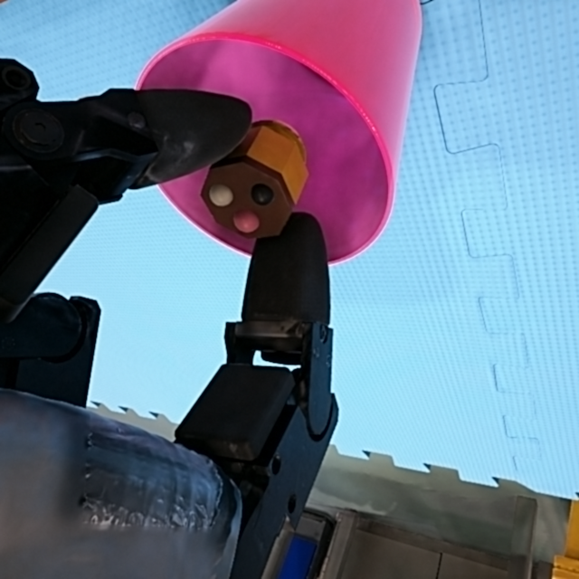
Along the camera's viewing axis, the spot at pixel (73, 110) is 0.090 meters out.
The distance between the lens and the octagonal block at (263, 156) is 0.125 meters.
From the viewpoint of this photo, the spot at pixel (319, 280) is 0.133 meters away.
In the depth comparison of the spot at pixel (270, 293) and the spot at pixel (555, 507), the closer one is the spot at pixel (270, 293).
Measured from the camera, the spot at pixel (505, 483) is 1.293 meters away.
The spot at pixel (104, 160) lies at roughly 0.104 meters from the camera.
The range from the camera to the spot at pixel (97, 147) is 0.091 meters.
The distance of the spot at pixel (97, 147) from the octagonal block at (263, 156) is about 0.044 meters.
